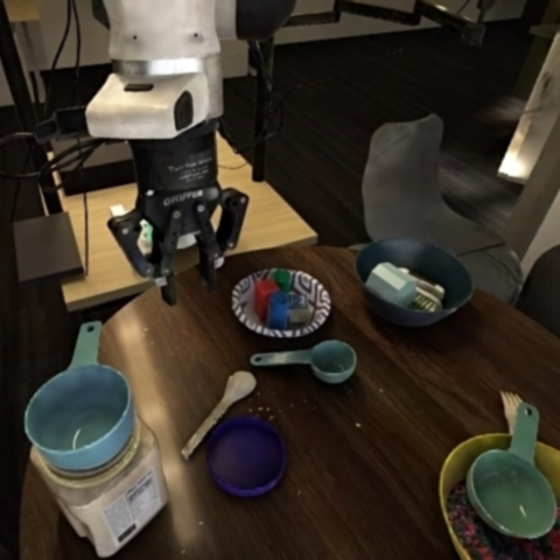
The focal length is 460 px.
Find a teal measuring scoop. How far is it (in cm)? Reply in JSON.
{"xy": [331, 369], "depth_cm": 64.5}
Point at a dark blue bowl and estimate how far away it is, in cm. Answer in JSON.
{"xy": [461, 279], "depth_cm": 71.4}
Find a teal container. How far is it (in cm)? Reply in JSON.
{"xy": [89, 413], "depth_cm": 44.6}
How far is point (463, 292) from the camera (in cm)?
69.5
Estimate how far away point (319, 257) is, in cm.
83.9
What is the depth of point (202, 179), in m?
0.389
